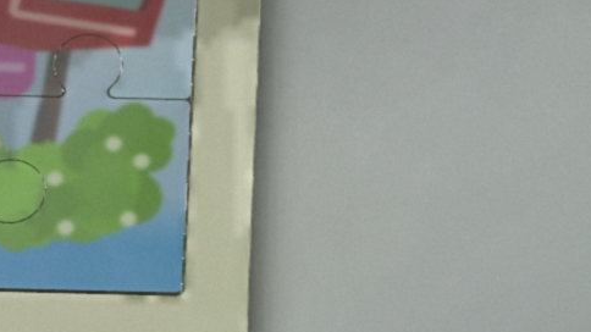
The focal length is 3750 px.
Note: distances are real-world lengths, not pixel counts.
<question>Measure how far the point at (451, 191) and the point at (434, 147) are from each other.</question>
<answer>The distance is about 7 mm.</answer>
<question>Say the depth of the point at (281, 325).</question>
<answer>Estimated at 523 mm.</answer>
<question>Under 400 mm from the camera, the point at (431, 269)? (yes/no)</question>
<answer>No</answer>
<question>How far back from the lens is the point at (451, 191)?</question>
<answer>Close to 532 mm.</answer>
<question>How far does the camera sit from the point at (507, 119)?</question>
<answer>About 537 mm.</answer>
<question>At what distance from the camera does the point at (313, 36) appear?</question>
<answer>Close to 543 mm.</answer>
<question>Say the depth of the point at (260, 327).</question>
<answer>Somewhere near 523 mm.</answer>
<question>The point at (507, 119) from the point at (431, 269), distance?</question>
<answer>Approximately 26 mm.</answer>
